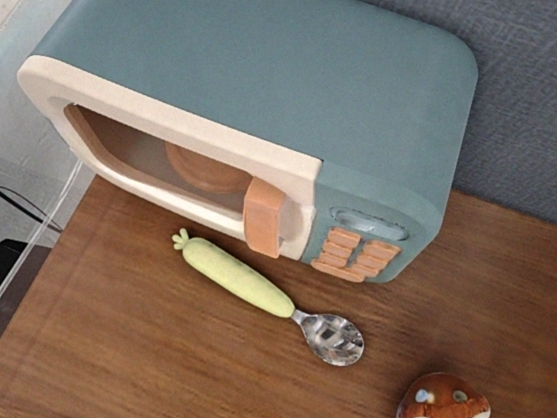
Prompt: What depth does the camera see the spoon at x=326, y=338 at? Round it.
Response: It's 35 cm away.

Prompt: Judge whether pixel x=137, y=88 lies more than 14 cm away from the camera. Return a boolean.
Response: true

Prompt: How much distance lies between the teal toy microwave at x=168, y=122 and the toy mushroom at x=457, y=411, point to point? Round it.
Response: Roughly 23 cm.

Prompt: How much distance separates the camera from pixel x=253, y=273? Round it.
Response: Pixel x=253, y=273 sits about 36 cm away.

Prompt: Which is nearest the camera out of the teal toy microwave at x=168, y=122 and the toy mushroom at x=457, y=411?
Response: The teal toy microwave is closer to the camera.

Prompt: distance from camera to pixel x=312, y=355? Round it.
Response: The depth is 35 cm.

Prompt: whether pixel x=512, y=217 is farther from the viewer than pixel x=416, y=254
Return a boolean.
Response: true

